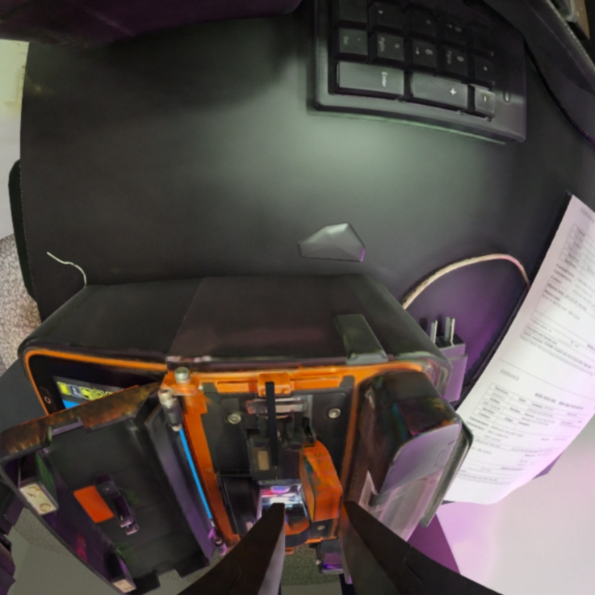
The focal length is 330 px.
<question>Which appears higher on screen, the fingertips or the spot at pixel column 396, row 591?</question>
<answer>In the camera image, the fingertips appear higher than the spot at pixel column 396, row 591.</answer>
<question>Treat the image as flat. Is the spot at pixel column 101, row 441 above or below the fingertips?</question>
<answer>In the image, the spot at pixel column 101, row 441 is above the fingertips.</answer>
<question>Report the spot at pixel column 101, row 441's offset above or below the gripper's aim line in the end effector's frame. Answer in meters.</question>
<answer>Move 0.012 m up.</answer>
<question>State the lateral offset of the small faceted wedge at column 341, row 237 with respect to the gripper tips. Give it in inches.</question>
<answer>0.8 in right or so.</answer>
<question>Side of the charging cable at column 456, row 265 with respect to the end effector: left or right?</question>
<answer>The charging cable at column 456, row 265? right.</answer>
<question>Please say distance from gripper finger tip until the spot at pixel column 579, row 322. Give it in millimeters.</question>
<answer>253 mm.</answer>
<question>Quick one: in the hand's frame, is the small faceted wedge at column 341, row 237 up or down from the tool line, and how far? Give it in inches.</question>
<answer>The gripper should go 3.6 in up.</answer>
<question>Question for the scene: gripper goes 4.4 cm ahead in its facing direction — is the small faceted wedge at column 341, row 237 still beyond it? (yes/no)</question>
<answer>Yes.</answer>
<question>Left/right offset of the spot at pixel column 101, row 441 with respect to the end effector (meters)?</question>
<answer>Looks like 0.085 m left.</answer>
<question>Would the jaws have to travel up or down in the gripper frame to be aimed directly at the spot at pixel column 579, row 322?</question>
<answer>Go up.</answer>
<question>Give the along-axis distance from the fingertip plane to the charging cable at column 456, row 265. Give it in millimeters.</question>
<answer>That'd be 107 mm.</answer>
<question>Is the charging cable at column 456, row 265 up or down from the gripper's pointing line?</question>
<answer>It's up in the gripper's frame.</answer>
